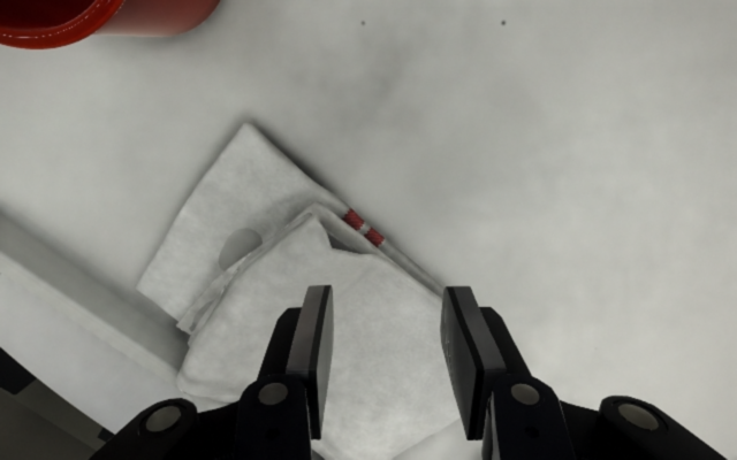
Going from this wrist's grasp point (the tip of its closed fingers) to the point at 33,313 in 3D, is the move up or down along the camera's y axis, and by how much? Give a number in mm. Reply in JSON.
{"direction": "down", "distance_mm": 34}

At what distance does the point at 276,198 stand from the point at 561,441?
0.179 m

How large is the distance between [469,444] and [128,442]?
272 millimetres

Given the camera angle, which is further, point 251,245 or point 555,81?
point 251,245

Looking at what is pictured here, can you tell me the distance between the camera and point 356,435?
263mm

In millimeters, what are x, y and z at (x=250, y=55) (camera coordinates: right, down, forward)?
(-57, -85, 199)

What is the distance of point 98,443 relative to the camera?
1.442 m

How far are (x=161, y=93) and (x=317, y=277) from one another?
0.406 ft

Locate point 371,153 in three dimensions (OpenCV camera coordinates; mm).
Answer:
(1, -40, 213)

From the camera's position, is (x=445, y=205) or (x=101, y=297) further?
(x=101, y=297)

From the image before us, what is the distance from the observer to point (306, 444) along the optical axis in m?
0.068

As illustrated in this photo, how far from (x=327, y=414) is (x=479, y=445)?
11.2cm

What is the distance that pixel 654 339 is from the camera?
241mm

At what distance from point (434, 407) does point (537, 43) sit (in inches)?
8.19

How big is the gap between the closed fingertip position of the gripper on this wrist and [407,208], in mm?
106

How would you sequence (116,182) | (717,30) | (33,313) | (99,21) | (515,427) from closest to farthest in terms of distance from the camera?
1. (515,427)
2. (99,21)
3. (717,30)
4. (116,182)
5. (33,313)

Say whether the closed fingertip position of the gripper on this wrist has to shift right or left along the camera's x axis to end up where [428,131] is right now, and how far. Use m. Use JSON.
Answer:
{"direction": "right", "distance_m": 0.024}

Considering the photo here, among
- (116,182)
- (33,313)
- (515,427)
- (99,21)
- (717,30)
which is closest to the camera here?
(515,427)

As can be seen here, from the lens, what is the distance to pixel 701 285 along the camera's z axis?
22.5cm

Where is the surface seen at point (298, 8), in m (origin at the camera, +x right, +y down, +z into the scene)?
(-0.032, -0.102, 0.189)

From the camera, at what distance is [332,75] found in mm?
199

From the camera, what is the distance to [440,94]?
0.198 metres

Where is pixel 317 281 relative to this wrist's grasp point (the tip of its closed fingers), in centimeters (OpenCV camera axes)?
(-3.3, 0.3, 8.7)

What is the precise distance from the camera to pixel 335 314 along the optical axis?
0.232m

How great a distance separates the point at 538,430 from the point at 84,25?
16.0 cm

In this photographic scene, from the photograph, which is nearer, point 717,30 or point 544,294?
point 717,30

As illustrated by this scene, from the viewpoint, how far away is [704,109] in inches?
7.52
